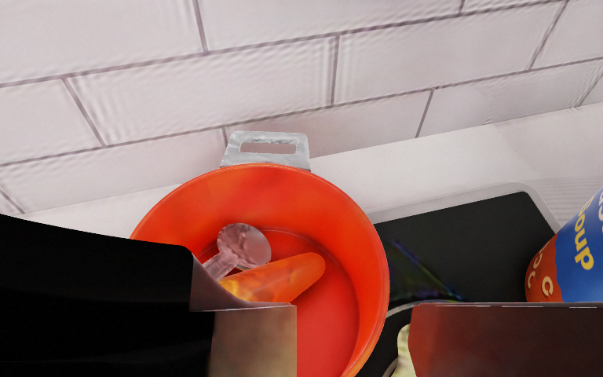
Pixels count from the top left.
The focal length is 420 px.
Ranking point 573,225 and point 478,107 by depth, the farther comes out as point 478,107.
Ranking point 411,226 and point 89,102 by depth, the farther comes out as point 411,226.
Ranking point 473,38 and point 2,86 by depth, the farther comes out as point 473,38.
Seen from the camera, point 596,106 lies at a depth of 24 centimetres.
